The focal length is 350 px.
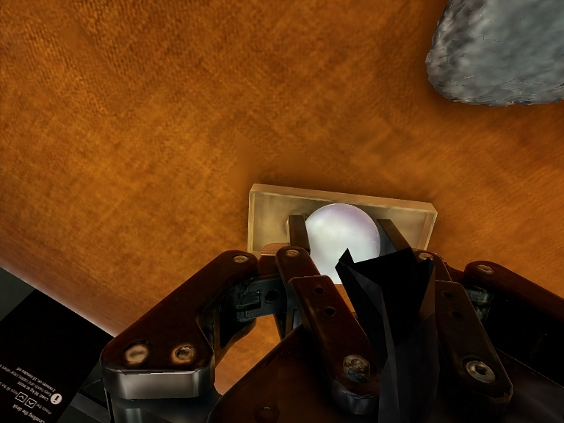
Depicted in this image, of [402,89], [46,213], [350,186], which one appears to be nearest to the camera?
[402,89]

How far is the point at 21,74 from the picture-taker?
16.3 centimetres

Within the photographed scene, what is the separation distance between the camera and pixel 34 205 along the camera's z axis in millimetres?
198

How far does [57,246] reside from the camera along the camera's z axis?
0.697ft

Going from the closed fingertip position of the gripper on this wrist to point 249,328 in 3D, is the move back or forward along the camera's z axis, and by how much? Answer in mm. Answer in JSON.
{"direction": "back", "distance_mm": 49}

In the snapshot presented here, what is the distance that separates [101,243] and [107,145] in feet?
0.20

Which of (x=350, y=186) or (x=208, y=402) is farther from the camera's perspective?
(x=350, y=186)

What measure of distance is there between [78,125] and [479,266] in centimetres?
18.4

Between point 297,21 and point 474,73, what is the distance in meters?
0.07

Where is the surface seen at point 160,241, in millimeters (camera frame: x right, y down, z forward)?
(-68, 17, 198)

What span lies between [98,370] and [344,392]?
1.18 metres

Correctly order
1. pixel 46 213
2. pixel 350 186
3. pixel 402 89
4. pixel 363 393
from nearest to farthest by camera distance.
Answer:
pixel 363 393 → pixel 402 89 → pixel 350 186 → pixel 46 213

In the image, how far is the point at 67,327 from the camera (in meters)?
0.30

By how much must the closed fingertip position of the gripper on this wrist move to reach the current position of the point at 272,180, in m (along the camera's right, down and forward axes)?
(-0.031, -0.027, 0.003)

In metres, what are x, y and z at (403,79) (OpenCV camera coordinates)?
(0.051, -0.055, 0.148)

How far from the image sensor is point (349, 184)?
17.1 centimetres

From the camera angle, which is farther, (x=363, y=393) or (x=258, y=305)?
(x=258, y=305)

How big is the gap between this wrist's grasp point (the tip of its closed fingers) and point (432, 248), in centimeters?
5.2

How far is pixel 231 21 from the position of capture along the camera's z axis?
5.70 inches

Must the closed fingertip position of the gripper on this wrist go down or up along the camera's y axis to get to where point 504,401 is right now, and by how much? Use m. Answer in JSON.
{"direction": "down", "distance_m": 0.024}

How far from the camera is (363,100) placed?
15.3 cm

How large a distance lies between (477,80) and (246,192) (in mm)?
108

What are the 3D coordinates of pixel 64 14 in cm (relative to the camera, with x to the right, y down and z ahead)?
(-9.2, -8.3, 15.0)

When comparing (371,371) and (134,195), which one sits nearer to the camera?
(371,371)

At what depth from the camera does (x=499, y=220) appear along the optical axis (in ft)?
0.56

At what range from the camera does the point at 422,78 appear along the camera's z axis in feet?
0.48
